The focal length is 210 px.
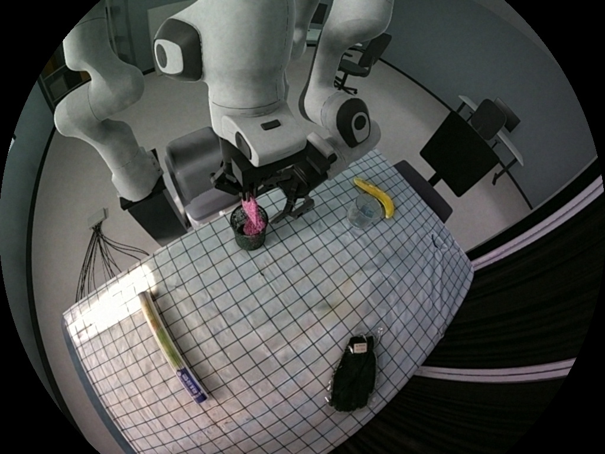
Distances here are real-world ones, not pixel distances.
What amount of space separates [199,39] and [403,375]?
0.785 m

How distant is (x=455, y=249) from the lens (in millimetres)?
698

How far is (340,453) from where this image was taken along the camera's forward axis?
0.344 meters

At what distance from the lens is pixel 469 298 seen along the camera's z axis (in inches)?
31.21

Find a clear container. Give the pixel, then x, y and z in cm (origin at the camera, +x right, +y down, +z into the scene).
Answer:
[360, 220], at (16.8, -2.0, 59.4)

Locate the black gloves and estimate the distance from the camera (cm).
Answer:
(361,362), 43.7 cm

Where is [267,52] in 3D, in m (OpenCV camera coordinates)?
(-0.030, -0.149, 0.133)

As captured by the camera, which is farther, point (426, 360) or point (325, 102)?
point (426, 360)

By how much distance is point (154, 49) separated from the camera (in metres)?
0.136

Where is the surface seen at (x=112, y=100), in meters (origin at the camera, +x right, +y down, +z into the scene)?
(-0.401, -0.267, 0.251)

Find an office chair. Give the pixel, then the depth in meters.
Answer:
[453,146], 0.987 meters

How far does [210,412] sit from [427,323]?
0.668m

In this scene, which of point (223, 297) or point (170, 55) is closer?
point (170, 55)

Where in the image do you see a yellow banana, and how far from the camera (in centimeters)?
[390,209], 67.1 centimeters

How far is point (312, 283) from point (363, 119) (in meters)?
0.409

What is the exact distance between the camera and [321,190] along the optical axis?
2.232 ft

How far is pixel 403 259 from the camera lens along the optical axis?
62.3 cm

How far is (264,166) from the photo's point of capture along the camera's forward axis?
0.716ft

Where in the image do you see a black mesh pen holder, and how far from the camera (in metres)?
[239,240], 0.495 metres

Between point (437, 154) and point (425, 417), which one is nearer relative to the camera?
point (425, 417)

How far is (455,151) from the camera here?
99.4 centimetres

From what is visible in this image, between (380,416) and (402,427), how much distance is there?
14.1 centimetres
